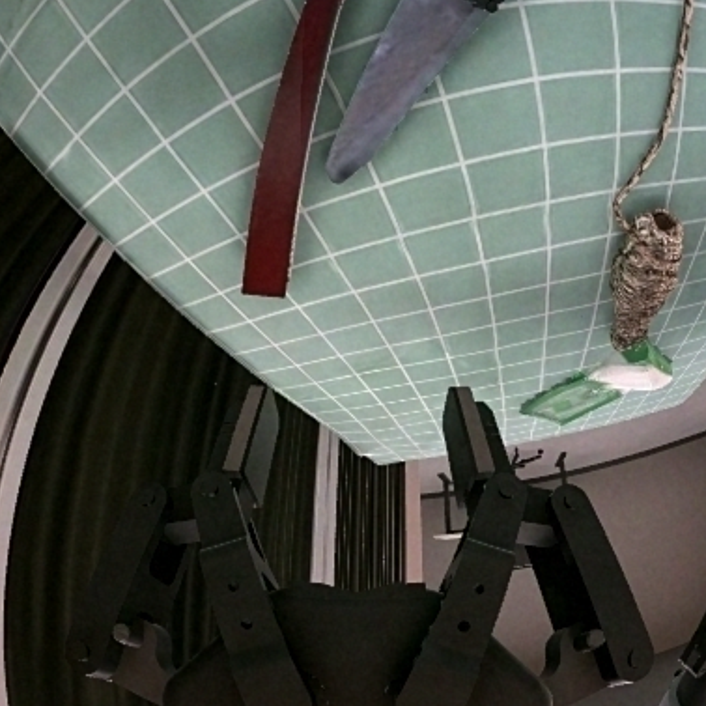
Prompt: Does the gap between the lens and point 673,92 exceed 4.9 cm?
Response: yes

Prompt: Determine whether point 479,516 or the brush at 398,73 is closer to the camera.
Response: point 479,516

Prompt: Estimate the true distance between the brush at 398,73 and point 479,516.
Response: 16.1 cm

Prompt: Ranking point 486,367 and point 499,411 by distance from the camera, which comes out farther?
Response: point 499,411

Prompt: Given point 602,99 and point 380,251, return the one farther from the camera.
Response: point 380,251

